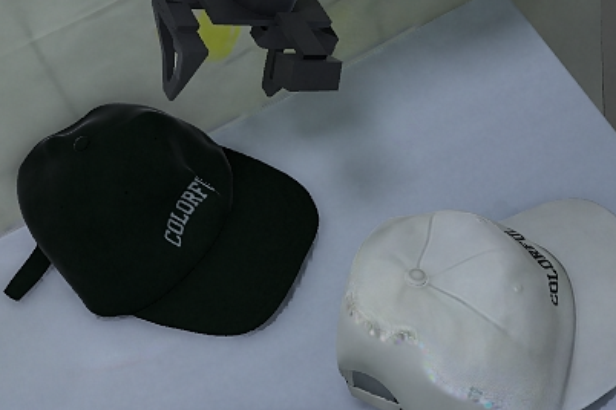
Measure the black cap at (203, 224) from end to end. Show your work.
True span ≈ 25.8 cm
Edges: (16, 191), (312, 244)
Span in pixels = √((312 − 16)² + (244 − 191)²) = 301 px
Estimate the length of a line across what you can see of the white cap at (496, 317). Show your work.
True span ≈ 20.7 cm
Edges: (398, 215), (584, 408)
Span in pixels = √((584 − 398)² + (408 − 215)²) = 268 px
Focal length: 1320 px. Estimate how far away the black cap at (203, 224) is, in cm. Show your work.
Depth = focal length × true span ÷ span in pixels = 1320 × 25.8 ÷ 301 = 113.1 cm
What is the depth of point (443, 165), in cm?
117.3
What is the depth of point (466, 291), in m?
0.932
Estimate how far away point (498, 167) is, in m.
1.164
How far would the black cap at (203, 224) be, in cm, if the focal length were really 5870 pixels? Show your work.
Depth = focal length × true span ÷ span in pixels = 5870 × 25.8 ÷ 301 = 503.1 cm
